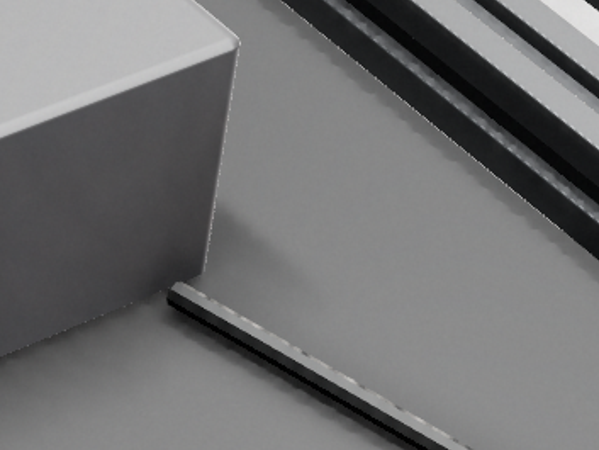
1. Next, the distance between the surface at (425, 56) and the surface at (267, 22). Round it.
It comes to 4 centimetres.
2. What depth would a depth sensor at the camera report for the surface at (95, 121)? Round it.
110 centimetres or so.
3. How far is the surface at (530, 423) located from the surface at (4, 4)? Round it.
roughly 16 centimetres
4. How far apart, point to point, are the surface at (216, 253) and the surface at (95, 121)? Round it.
Roughly 8 centimetres in a straight line.
